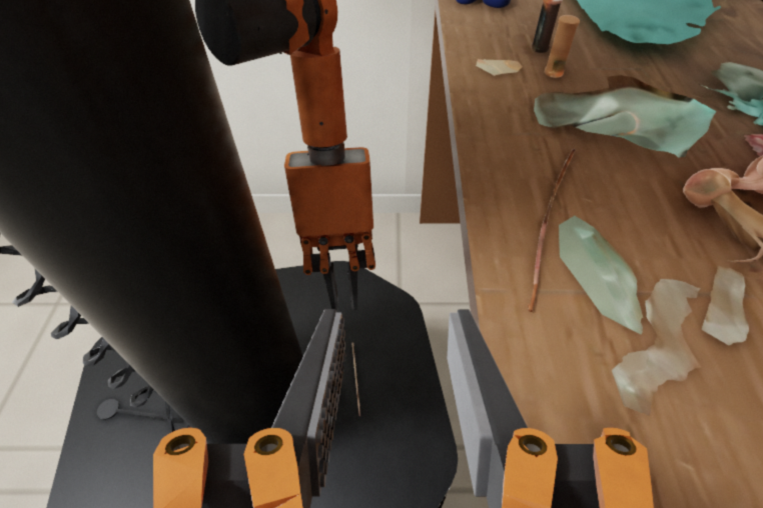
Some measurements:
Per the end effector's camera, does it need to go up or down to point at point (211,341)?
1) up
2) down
2
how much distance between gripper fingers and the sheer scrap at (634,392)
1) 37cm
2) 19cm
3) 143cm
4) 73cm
2
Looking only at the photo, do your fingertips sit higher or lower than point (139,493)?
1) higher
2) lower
1
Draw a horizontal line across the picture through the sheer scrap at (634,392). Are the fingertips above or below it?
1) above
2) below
1
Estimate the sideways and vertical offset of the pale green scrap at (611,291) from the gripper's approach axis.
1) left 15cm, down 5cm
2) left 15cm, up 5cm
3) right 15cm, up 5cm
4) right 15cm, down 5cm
4
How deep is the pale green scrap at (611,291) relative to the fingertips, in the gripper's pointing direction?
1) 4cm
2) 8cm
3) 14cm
3
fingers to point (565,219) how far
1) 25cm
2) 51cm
1
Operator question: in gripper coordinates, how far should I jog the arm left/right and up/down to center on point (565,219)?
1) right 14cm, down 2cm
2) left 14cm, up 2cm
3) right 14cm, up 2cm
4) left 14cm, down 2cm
1
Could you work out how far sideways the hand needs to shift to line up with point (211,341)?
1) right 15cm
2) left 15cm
2
